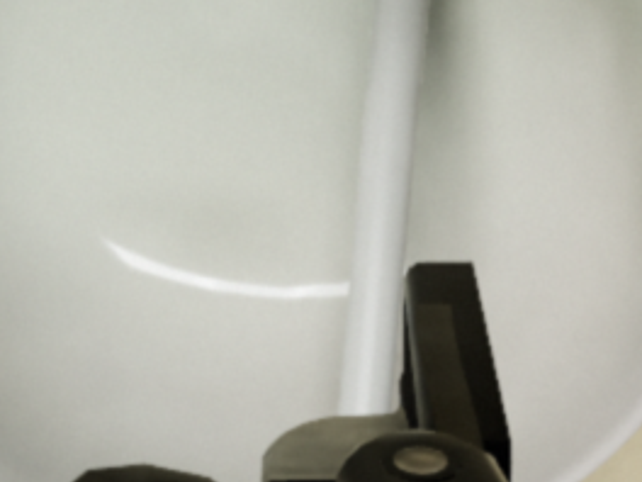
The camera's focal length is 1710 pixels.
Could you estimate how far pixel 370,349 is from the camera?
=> 0.265 m.
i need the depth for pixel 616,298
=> 0.268 m.
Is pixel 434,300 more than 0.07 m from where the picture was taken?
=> Yes.
